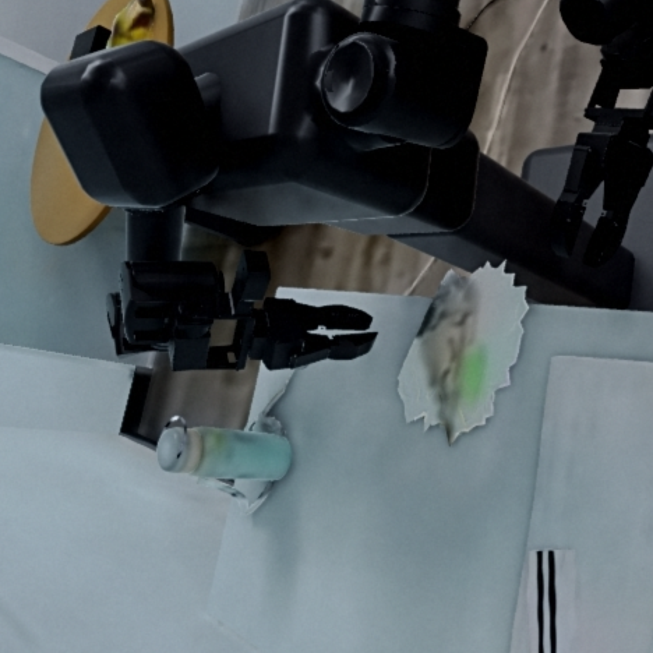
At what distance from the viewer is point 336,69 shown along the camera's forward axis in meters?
0.606

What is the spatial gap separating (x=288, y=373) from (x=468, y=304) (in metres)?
0.410

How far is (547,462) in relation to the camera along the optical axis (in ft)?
2.712

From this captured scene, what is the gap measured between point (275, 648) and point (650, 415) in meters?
0.726

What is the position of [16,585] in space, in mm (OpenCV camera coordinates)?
(-541, 452, 1282)

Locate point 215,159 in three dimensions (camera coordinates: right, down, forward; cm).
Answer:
(-11.3, -17.3, 70.4)

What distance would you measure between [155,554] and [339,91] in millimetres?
1264

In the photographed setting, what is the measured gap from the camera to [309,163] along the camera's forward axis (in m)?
0.665

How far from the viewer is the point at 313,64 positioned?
0.652 m

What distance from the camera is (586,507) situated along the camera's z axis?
2.544 feet

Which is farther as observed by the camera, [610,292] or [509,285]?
[610,292]

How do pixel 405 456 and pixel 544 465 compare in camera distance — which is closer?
pixel 544 465

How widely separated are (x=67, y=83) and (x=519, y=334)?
611 millimetres

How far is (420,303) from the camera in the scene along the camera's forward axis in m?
1.049

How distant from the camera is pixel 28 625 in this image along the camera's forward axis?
113.3cm

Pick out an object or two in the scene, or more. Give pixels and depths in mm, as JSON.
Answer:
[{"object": "water bottle", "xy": [216, 456], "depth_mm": 1104}]

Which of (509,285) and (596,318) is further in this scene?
(509,285)

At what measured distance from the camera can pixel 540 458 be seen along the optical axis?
0.838 meters
